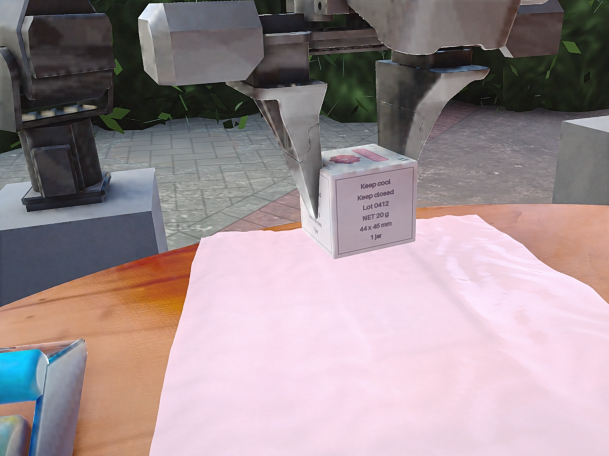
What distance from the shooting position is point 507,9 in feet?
0.566

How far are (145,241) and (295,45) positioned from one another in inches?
10.33

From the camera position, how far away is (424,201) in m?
2.041

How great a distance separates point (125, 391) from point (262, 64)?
14.0 cm

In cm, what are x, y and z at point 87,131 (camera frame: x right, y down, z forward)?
(-18.1, -8.0, 44.2)

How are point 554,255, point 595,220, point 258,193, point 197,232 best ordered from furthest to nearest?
point 258,193 → point 197,232 → point 595,220 → point 554,255

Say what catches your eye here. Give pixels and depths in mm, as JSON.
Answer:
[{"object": "small white box", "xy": [353, 194], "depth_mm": 243}]

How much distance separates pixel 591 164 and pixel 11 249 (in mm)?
592

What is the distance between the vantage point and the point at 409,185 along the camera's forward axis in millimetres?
253

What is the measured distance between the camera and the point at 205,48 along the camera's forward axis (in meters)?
0.189

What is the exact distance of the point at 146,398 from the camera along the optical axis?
20.5 centimetres

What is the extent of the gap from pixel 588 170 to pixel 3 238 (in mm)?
597

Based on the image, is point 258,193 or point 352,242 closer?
point 352,242

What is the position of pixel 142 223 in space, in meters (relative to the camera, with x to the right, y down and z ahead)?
(-0.128, -0.003, 0.421)

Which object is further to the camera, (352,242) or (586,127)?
(586,127)

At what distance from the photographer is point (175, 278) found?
300 millimetres

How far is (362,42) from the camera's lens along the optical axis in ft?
0.779

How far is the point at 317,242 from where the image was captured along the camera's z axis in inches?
10.54
